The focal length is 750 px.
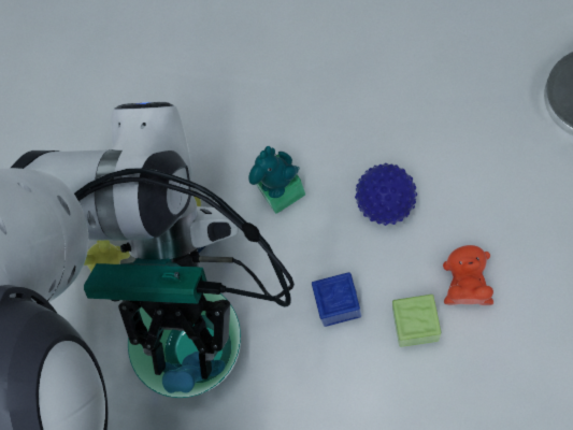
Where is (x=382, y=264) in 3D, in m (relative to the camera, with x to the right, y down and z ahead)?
(0.135, 0.071, 1.064)

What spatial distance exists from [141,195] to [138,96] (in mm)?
517

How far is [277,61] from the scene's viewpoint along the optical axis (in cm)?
120.3

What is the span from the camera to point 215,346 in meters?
0.923

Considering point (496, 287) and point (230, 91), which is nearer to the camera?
point (496, 287)

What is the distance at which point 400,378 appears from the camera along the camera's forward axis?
1006mm

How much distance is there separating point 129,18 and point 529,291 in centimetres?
78.0

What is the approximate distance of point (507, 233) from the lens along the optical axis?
1054 mm

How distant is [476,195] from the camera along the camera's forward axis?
42.52 inches

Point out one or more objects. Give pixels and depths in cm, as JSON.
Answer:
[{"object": "dark teal animal toy", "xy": [273, 175], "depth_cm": 103.1}, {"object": "blue block", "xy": [334, 296], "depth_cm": 100.4}, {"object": "light green block", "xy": [421, 327], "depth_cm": 97.2}, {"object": "orange toy", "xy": [475, 258], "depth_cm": 101.0}, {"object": "purple spiky ball", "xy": [382, 203], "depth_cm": 101.5}]

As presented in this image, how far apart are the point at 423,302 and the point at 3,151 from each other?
0.712m

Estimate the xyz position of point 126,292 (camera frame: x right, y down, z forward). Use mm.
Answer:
(-175, 85, 821)

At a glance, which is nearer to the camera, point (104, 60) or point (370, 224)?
point (370, 224)

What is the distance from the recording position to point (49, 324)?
0.410 metres

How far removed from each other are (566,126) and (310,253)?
0.410m

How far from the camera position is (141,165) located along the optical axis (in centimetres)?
75.0

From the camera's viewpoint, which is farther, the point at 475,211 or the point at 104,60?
the point at 104,60

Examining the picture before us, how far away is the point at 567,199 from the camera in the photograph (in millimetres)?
1059
